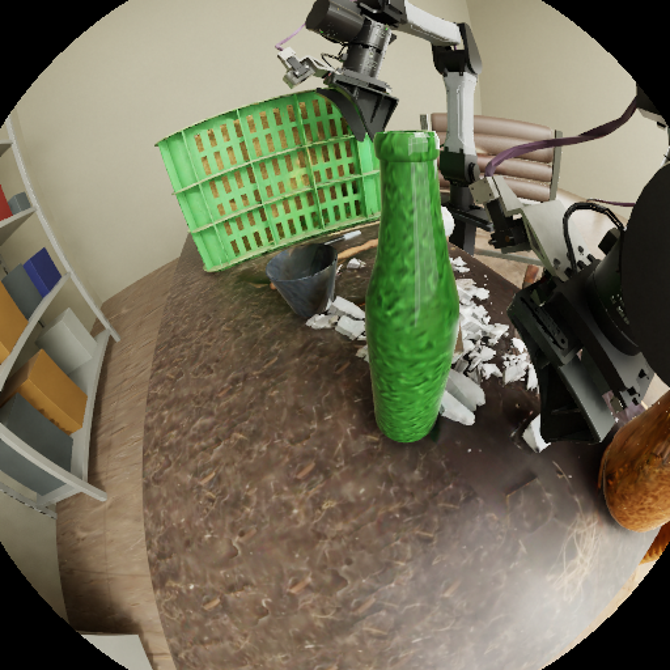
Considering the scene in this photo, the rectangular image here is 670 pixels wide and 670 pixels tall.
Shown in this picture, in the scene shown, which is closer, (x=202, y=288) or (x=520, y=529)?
(x=520, y=529)

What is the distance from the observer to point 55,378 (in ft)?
2.10

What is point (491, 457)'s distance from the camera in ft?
0.63

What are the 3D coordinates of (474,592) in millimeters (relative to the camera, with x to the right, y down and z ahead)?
(103, 189, 116)

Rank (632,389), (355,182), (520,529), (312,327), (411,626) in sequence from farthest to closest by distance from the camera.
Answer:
(355,182) > (312,327) > (520,529) > (411,626) > (632,389)

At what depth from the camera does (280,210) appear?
1.609 feet

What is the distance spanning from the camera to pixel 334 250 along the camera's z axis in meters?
0.34

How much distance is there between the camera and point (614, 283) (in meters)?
0.08

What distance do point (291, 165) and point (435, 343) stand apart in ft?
1.55

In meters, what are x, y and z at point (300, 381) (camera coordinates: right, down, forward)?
(-0.038, 0.051, 0.292)

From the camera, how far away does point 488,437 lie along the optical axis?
0.674ft

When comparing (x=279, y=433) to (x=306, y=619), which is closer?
(x=306, y=619)

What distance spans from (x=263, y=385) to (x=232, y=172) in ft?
1.26

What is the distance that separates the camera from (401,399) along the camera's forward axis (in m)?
0.17

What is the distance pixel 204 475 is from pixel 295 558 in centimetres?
12.1

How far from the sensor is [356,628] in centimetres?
11.3

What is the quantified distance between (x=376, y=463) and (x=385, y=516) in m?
0.05
